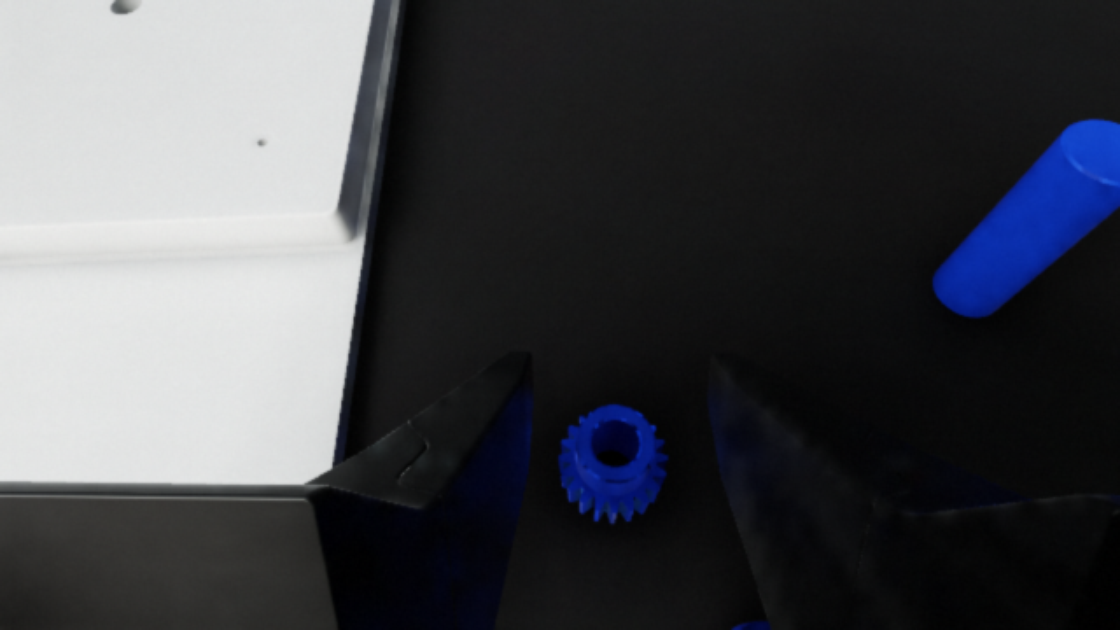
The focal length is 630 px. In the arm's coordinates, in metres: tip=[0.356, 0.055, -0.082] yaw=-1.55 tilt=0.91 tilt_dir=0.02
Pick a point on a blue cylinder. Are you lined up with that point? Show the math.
Blue cylinder: pixel (1059, 217)
Going straight down, the gripper lands at: (616, 405)
Offset right in the picture ≈ 0.085 m
Offset up in the picture ≈ 0.031 m
Picture right, in the arm's axes = (cos(yaw), sin(yaw)) = (cos(-1.55), sin(-1.55)) = (0.021, -1.000)
Picture up, in the arm's axes = (-sin(yaw), cos(yaw)) = (1.000, 0.021)
Move = offset right × picture right + offset up × picture up = 0.085 × (0.021, -1.000) + 0.031 × (1.000, 0.021) = (0.033, -0.084) m
Target = tip + move = (0.356, 0.055) + (0.033, -0.084) = (0.389, -0.029) m
Length of the move = √(0.033² + (-0.084)²) = 0.090 m
Lined up (within 0.02 m)? 0.090 ≥ 0.02, so no
